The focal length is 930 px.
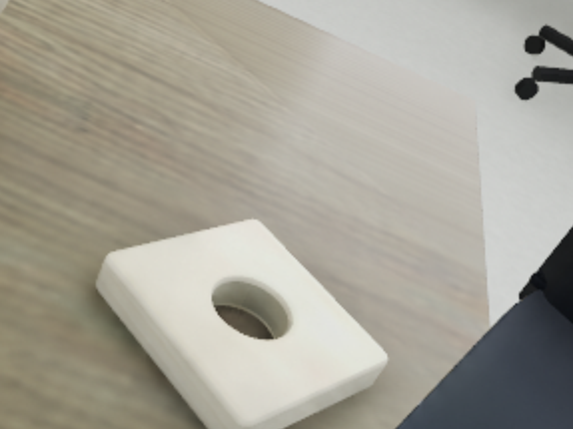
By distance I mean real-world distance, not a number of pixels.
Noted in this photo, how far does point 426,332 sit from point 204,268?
0.06m

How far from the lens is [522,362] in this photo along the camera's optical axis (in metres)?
0.07

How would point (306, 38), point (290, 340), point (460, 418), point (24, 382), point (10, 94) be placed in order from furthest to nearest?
point (306, 38), point (10, 94), point (290, 340), point (24, 382), point (460, 418)

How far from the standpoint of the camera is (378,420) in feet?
0.62

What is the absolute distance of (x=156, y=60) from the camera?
26.6cm

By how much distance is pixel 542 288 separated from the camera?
0.272 ft

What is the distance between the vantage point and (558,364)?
75mm

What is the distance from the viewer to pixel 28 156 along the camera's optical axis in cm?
20.8

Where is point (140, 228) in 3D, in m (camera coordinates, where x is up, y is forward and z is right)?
(-0.003, 0.204, -0.032)

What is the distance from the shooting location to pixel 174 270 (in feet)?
0.60

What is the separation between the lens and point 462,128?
316 mm

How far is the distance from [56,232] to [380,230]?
8.9 cm

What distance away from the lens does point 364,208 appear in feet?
0.82

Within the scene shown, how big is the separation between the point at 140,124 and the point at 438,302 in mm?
87

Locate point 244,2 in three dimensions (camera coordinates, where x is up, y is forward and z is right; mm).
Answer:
(74, 324, -15)

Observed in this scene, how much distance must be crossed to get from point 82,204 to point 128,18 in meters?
0.10

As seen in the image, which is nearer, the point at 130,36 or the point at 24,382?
the point at 24,382

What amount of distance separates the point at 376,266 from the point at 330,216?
1.9 cm

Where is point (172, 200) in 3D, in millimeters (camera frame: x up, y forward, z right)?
(3, 217, -27)

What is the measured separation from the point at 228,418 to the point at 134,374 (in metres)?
0.02

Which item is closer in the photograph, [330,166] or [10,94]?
[10,94]

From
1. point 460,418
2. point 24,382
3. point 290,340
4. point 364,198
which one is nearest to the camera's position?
point 460,418

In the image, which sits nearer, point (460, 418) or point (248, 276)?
point (460, 418)
